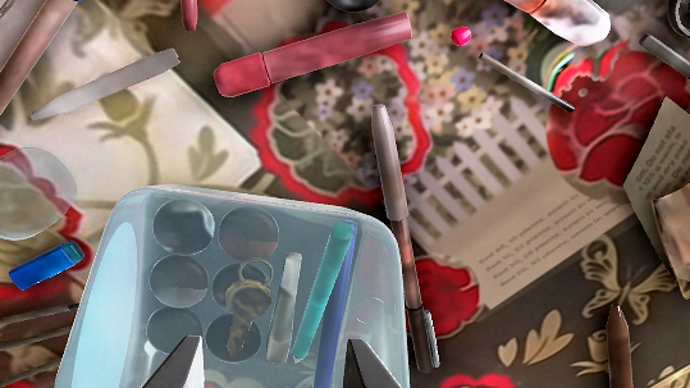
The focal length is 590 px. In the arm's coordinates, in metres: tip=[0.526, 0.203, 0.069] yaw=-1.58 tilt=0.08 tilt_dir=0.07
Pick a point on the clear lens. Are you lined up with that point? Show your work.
Clear lens: pixel (22, 201)
Spot straight below the gripper: (281, 120)
Offset right in the picture ≈ -0.111 m
Offset up in the picture ≈ -0.038 m
Picture right, in the arm's axes = (cos(yaw), sin(yaw)) = (cos(-1.58), sin(-1.58)) = (-0.009, -1.000)
Picture up, in the arm's axes = (-sin(yaw), cos(yaw)) = (1.000, -0.009)
Move = offset right × picture right + offset up × picture up = -0.111 × (-0.009, -1.000) + (-0.038) × (1.000, -0.009) = (-0.037, 0.111) m
New position = tip + move = (0.526, 0.203) + (-0.037, 0.111) = (0.489, 0.314) m
Distance to move = √((-0.037)² + 0.111²) = 0.117 m
Lined up (within 0.02 m)? 0.117 ≥ 0.02, so no
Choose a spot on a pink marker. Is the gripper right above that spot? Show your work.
Pink marker: pixel (338, 46)
Spot straight below the gripper: (281, 120)
Offset right in the picture ≈ 0.021 m
Offset up in the picture ≈ 0.033 m
Picture right, in the arm's axes = (cos(yaw), sin(yaw)) = (cos(-1.58), sin(-1.58)) = (-0.009, -1.000)
Picture up, in the arm's axes = (-sin(yaw), cos(yaw)) = (1.000, -0.009)
Move = offset right × picture right + offset up × picture up = 0.021 × (-0.009, -1.000) + 0.033 × (1.000, -0.009) = (0.033, -0.021) m
New position = tip + move = (0.526, 0.203) + (0.033, -0.021) = (0.559, 0.182) m
Distance to move = √(0.033² + (-0.021)²) = 0.039 m
Lined up (within 0.02 m)? 0.039 ≥ 0.02, so no
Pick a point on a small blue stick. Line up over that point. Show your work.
Small blue stick: pixel (26, 272)
Spot straight below the gripper: (281, 120)
Offset right in the picture ≈ -0.113 m
Offset up in the picture ≈ -0.072 m
Picture right, in the arm's axes = (cos(yaw), sin(yaw)) = (cos(-1.58), sin(-1.58)) = (-0.009, -1.000)
Picture up, in the arm's axes = (-sin(yaw), cos(yaw)) = (1.000, -0.009)
Move = offset right × picture right + offset up × picture up = -0.113 × (-0.009, -1.000) + (-0.072) × (1.000, -0.009) = (-0.071, 0.114) m
New position = tip + move = (0.526, 0.203) + (-0.071, 0.114) = (0.455, 0.317) m
Distance to move = √((-0.071)² + 0.114²) = 0.134 m
Lined up already (within 0.02 m)? 0.134 ≥ 0.02, so no
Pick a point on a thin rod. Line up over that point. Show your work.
Thin rod: pixel (49, 365)
Spot straight below the gripper: (281, 120)
Offset right in the picture ≈ -0.112 m
Offset up in the picture ≈ -0.129 m
Picture right, in the arm's axes = (cos(yaw), sin(yaw)) = (cos(-1.58), sin(-1.58)) = (-0.009, -1.000)
Picture up, in the arm's axes = (-sin(yaw), cos(yaw)) = (1.000, -0.009)
Move = offset right × picture right + offset up × picture up = -0.112 × (-0.009, -1.000) + (-0.129) × (1.000, -0.009) = (-0.128, 0.113) m
New position = tip + move = (0.526, 0.203) + (-0.128, 0.113) = (0.398, 0.316) m
Distance to move = √((-0.128)² + 0.113²) = 0.171 m
Lined up already (within 0.02 m)? 0.171 ≥ 0.02, so no
